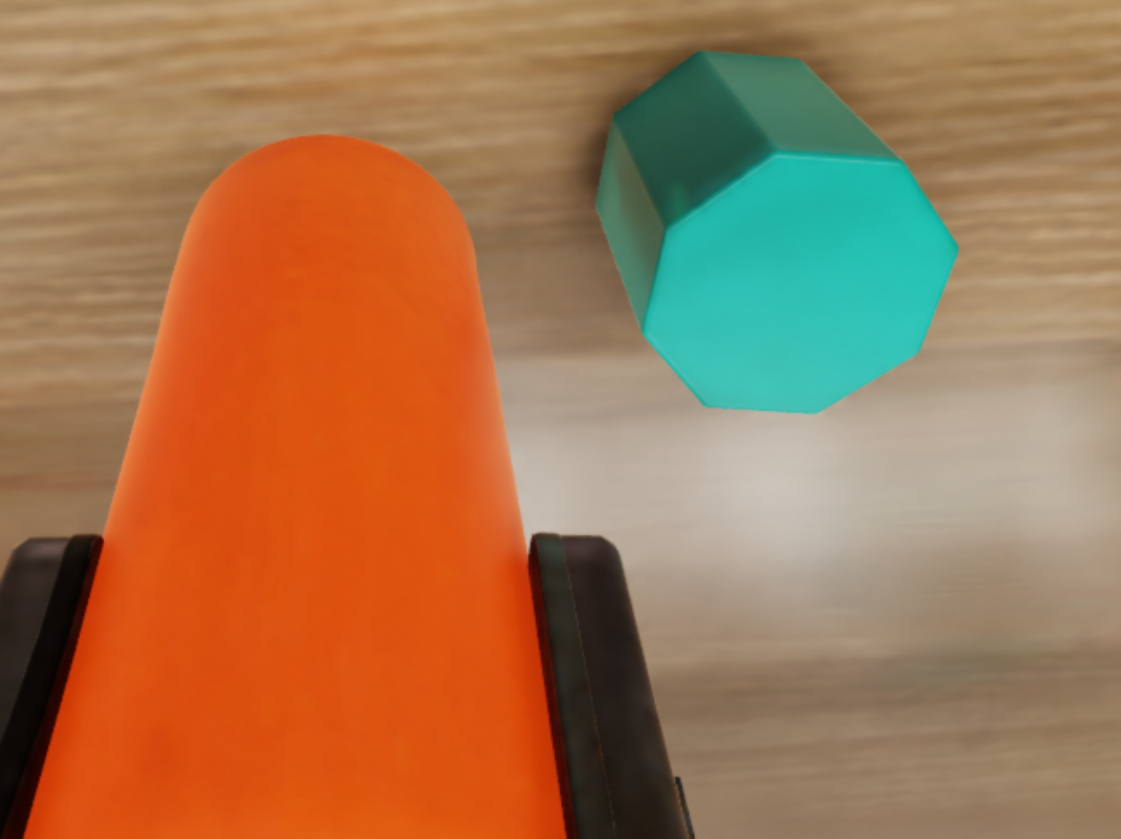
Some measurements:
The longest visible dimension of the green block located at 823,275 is 53 mm.
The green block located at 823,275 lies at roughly 138 mm from the camera.
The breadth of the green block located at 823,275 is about 37 mm.
